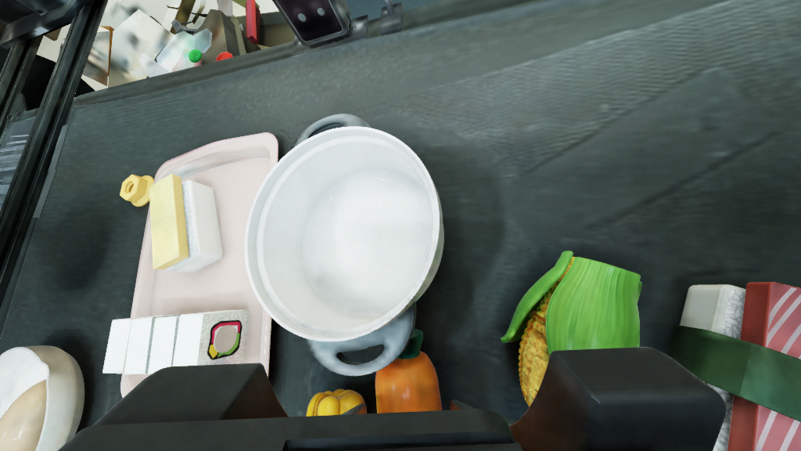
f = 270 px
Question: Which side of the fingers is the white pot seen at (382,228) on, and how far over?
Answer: 0.016 m left

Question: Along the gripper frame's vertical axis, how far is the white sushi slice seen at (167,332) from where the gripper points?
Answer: 0.010 m up

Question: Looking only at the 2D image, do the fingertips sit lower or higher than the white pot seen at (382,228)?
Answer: lower

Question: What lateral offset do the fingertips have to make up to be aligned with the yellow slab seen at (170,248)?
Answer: 0.180 m left

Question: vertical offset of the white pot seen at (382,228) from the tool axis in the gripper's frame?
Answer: 0.076 m up

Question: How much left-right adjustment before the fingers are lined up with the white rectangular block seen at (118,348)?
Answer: 0.206 m left

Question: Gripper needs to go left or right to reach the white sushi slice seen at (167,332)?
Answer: left

